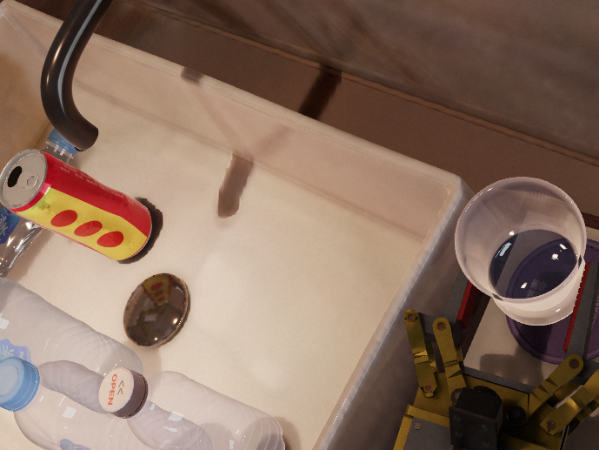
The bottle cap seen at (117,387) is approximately 34 mm in width.
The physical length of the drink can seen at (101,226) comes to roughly 149 mm.
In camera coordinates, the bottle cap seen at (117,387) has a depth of 733 mm.
